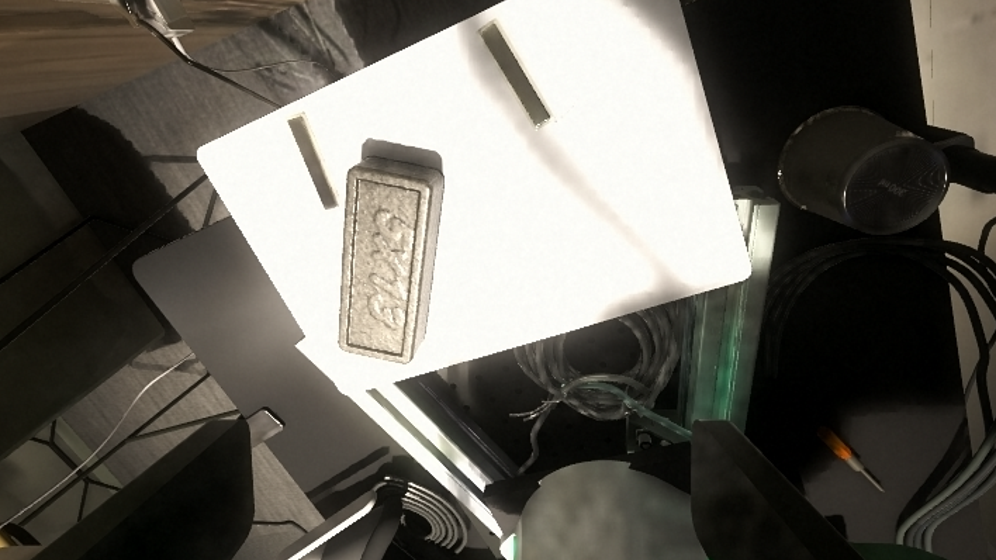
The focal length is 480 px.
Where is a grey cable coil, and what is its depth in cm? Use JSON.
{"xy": [591, 405], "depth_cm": 38.6}
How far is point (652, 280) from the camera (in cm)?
30.0
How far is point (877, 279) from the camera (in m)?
0.347
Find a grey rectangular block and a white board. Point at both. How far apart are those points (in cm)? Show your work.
Grey rectangular block: pixel (391, 303), depth ≈ 29.7 cm
White board: pixel (531, 228), depth ≈ 29.7 cm
Offset across the image ≈ 9.9 cm
Depth offset = 29.7 - 29.7 = 0.0 cm
Distance = √(offset across the image² + depth offset²) = √(9.9² + 0.0²) = 9.9 cm
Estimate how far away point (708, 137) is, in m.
0.266
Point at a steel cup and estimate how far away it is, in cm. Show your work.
Location: (870, 185)
Opposite edges: (844, 224), (883, 118)
Apparent size = √((883 - 844)² + (224 - 118)²) = 113 px
Actual size ≈ 6.7 cm
Distance = focal length · actual size / apparent size = 480 · 6.7 / 113 = 28.5 cm
